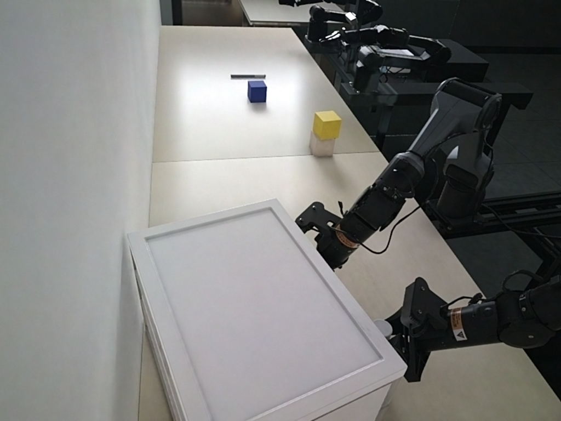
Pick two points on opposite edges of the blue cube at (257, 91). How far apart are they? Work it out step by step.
Real size ≈ 8.1 cm
Opposite edges: (257, 80), (257, 102)
Size in the image = 102 - 80 = 22 px
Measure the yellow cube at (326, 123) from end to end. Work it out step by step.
Real size ≈ 8.6 cm
Opposite edges: (325, 139), (328, 111)
Size in the image = sqrt((328 - 325)^2 + (139 - 111)^2) = 28 px
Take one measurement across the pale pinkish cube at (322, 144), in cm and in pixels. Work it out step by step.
Real size ≈ 7.9 cm
Opposite edges: (309, 142), (334, 147)
Size in the image = sqrt((334 - 309)^2 + (147 - 142)^2) = 25 px
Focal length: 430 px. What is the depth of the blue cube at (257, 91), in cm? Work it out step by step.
Depth = focal length * real size / size in the image = 430 * 8.1 / 22 = 158.3 cm
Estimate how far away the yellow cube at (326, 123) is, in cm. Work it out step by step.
Depth = focal length * real size / size in the image = 430 * 8.6 / 28 = 132.1 cm
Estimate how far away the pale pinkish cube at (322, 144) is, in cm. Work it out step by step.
Depth = focal length * real size / size in the image = 430 * 7.9 / 25 = 135.9 cm
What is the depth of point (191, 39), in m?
2.053
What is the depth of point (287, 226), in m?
0.670
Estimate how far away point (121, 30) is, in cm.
74.6
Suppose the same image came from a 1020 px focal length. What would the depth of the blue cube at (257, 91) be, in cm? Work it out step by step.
Depth = focal length * real size / size in the image = 1020 * 8.1 / 22 = 375.5 cm
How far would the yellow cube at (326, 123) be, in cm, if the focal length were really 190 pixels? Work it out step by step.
Depth = focal length * real size / size in the image = 190 * 8.6 / 28 = 58.4 cm
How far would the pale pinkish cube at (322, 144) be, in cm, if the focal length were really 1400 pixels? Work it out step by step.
Depth = focal length * real size / size in the image = 1400 * 7.9 / 25 = 442.4 cm
